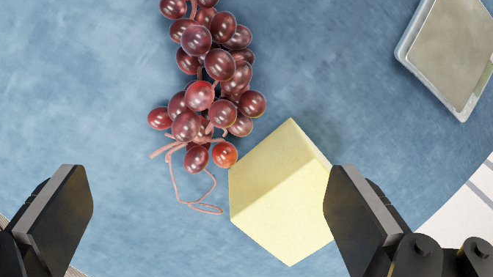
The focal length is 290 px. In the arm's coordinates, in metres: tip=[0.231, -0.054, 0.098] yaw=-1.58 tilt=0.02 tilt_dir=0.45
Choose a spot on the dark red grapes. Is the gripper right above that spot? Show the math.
Dark red grapes: at (228, 108)
Spot straight below the gripper: (210, 100)
Error right in the image ≈ 0.011 m
Error up in the image ≈ -0.001 m
Image right, in the arm's axes = (cos(yaw), sin(yaw)) = (cos(-1.58), sin(-1.58)) = (-0.009, -1.000)
Image up, in the arm's axes = (-sin(yaw), cos(yaw)) = (1.000, -0.009)
Move = error right * image right + error up * image up = 0.011 * (-0.009, -1.000) + (-0.001) * (1.000, -0.009) = (-0.001, -0.011) m
Goal = tip + move = (0.231, -0.054) + (-0.001, -0.011) = (0.230, -0.065) m
Length of the move = sqrt((-0.001)^2 + (-0.011)^2) = 0.011 m
Lined up (within 0.02 m)? 0.011 < 0.02, so yes
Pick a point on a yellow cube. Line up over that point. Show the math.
Yellow cube: at (263, 211)
Spot straight below the gripper: (210, 100)
Error right in the image ≈ 0.035 m
Error up in the image ≈ -0.063 m
Image right, in the arm's axes = (cos(yaw), sin(yaw)) = (cos(-1.58), sin(-1.58)) = (-0.009, -1.000)
Image up, in the arm's axes = (-sin(yaw), cos(yaw)) = (1.000, -0.009)
Move = error right * image right + error up * image up = 0.035 * (-0.009, -1.000) + (-0.063) * (1.000, -0.009) = (-0.063, -0.034) m
Goal = tip + move = (0.231, -0.054) + (-0.063, -0.034) = (0.168, -0.088) m
Length of the move = sqrt((-0.063)^2 + (-0.034)^2) = 0.072 m
Lined up to begin with (within 0.02 m)? 0.072 >= 0.02, so no
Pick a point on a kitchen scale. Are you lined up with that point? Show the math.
Kitchen scale: at (447, 41)
Spot straight below the gripper: (210, 100)
Error right in the image ≈ 0.200 m
Error up in the image ≈ 0.052 m
Image right, in the arm's axes = (cos(yaw), sin(yaw)) = (cos(-1.58), sin(-1.58)) = (-0.009, -1.000)
Image up, in the arm's axes = (-sin(yaw), cos(yaw)) = (1.000, -0.009)
Move = error right * image right + error up * image up = 0.200 * (-0.009, -1.000) + 0.052 * (1.000, -0.009) = (0.050, -0.200) m
Goal = tip + move = (0.231, -0.054) + (0.050, -0.200) = (0.281, -0.254) m
Length of the move = sqrt(0.050^2 + (-0.200)^2) = 0.206 m
Lined up (within 0.02 m)? 0.206 >= 0.02, so no
